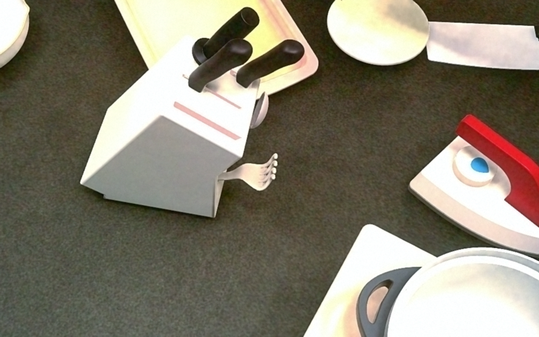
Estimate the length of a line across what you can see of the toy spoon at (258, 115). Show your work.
Actual size ≈ 2.6 cm
Edge pixels: (254, 127), (267, 94)
Apparent size = √((267 - 254)² + (127 - 94)²) = 35 px
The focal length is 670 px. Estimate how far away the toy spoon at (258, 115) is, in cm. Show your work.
Distance = focal length × actual size / apparent size = 670 × 2.6 / 35 = 49.8 cm
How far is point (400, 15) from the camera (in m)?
0.661
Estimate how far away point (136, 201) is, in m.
0.534
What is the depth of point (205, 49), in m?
0.451
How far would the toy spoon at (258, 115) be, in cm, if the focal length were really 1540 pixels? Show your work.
Distance = focal length × actual size / apparent size = 1540 × 2.6 / 35 = 114.4 cm
